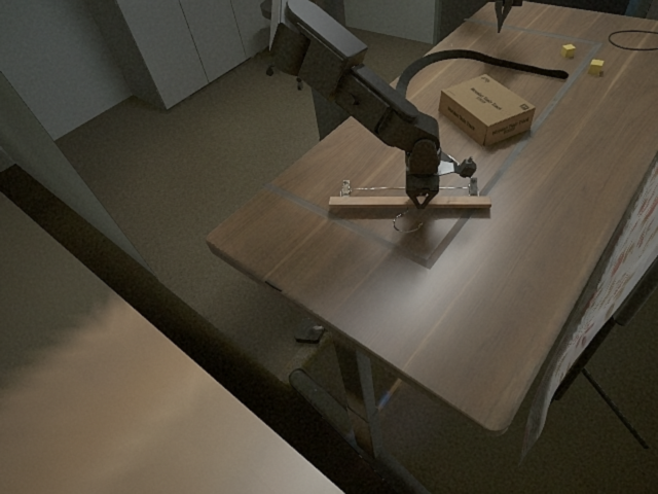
3D dist the spot at (157, 247) to the wooden hanger at (334, 201) (centimeters):
155
distance between the floral cloth backdrop at (631, 245) and the spot at (652, 358) (centimeters):
119
closer: the brown cardboard box at (489, 105) or the floral cloth backdrop at (631, 245):
floral cloth backdrop
the wooden hanger at (334, 201) camera range (centimeters):
99
